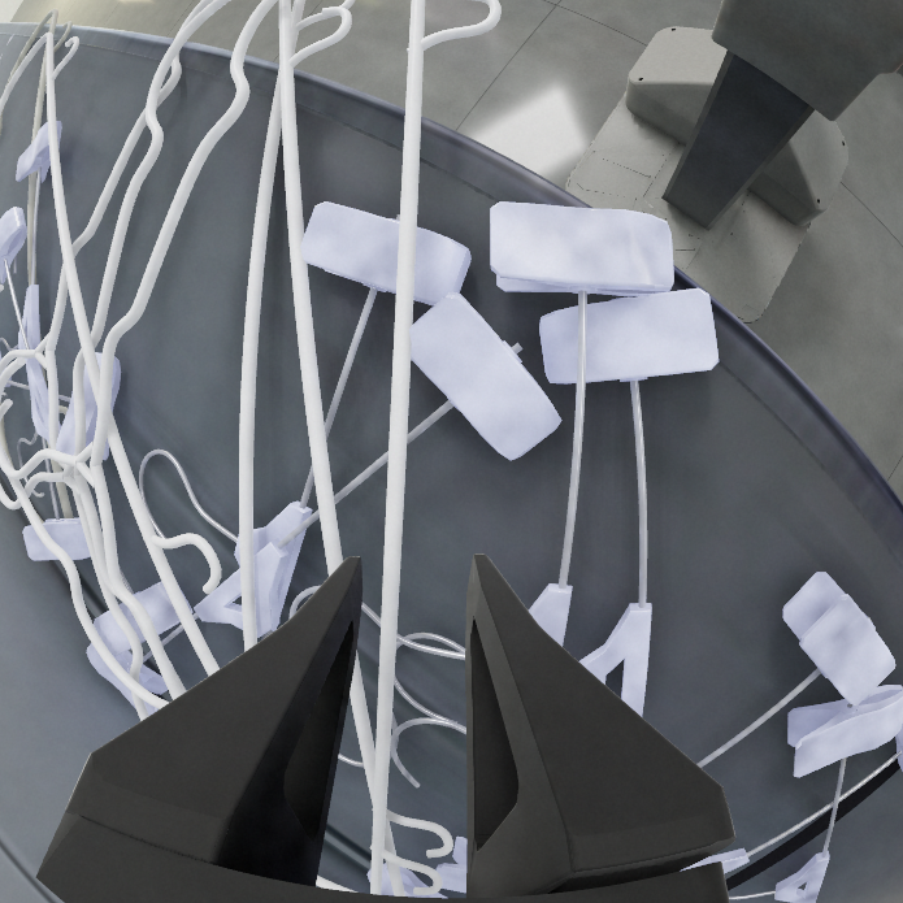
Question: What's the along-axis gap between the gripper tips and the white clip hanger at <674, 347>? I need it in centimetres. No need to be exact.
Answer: Approx. 3 cm.

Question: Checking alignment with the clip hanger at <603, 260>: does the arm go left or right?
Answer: That's right.

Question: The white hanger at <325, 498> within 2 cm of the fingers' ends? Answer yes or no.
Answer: no

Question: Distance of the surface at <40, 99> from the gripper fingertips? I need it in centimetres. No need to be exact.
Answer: Looks like 41 cm.

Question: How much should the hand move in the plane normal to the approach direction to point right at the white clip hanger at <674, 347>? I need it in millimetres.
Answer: Move the gripper 65 mm to the right and 49 mm up.

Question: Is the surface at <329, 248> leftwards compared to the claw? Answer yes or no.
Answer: yes

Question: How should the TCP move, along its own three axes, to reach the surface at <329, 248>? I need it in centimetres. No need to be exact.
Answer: The hand-frame displacement from the fingertips to the surface at <329, 248> is 3 cm to the left, 6 cm up and 7 cm forward.

